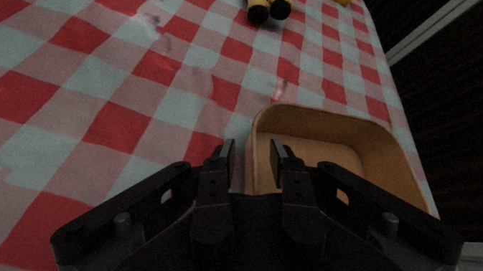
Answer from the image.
Input: How far is the surface at (119, 81) from my fingertips? No need to be exact.
Output: 6 inches.
Input: What is the separation between the fingertips and the surface at (400, 134)? No need to be exact.
Output: 11 inches.
